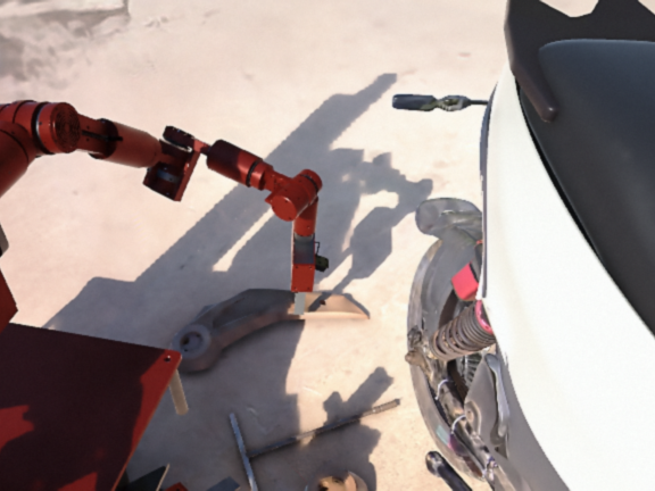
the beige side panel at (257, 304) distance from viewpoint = 1.50 meters
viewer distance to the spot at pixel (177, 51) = 2.71 meters
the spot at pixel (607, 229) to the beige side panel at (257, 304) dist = 0.98 meters
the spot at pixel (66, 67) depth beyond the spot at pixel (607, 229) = 2.04 meters
